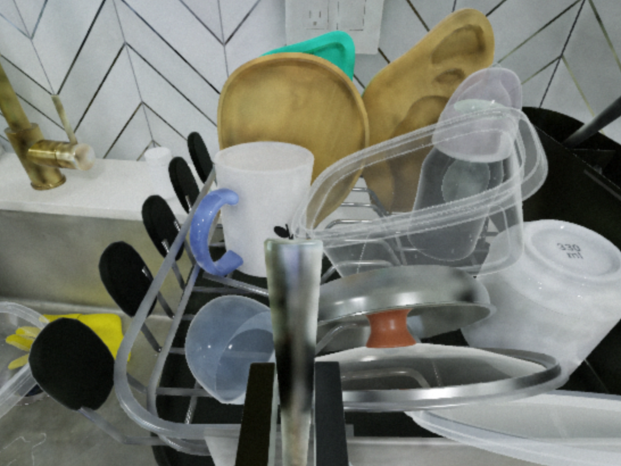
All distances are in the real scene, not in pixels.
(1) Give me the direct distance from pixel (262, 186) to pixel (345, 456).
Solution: About 0.208 meters, straight-line.
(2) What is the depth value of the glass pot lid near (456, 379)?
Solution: About 0.136 meters.
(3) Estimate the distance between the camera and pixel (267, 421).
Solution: The camera is 0.081 meters from pixel (267, 421).
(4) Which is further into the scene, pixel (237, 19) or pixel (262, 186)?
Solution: I'd go with pixel (237, 19).
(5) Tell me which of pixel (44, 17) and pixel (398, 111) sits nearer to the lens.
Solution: The nearer one is pixel (398, 111).
